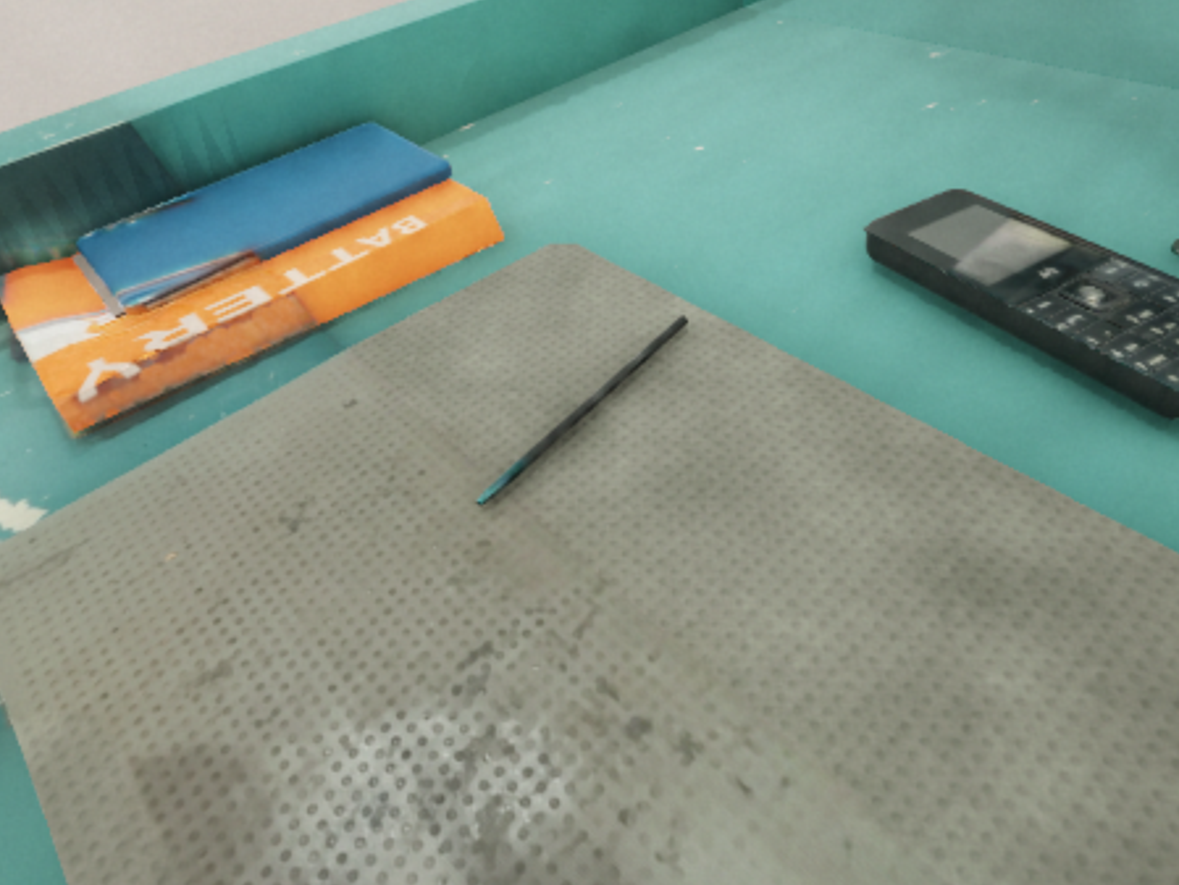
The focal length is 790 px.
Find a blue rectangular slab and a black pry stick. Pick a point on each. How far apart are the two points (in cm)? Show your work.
Blue rectangular slab: at (190, 242), depth ≈ 34.5 cm
Black pry stick: at (555, 434), depth ≈ 25.9 cm
Offset in the image plane ≈ 17.5 cm
Depth offset = 34.5 - 25.9 = 8.6 cm
Distance = sqrt(offset in the image plane^2 + depth offset^2) = sqrt(17.5^2 + 8.6^2) = 19.5 cm
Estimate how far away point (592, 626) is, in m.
0.209
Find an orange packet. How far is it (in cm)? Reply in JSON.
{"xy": [116, 371], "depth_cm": 29.1}
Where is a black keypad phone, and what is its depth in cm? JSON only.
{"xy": [1114, 303], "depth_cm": 25.5}
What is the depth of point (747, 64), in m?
0.488
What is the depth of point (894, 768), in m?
0.174
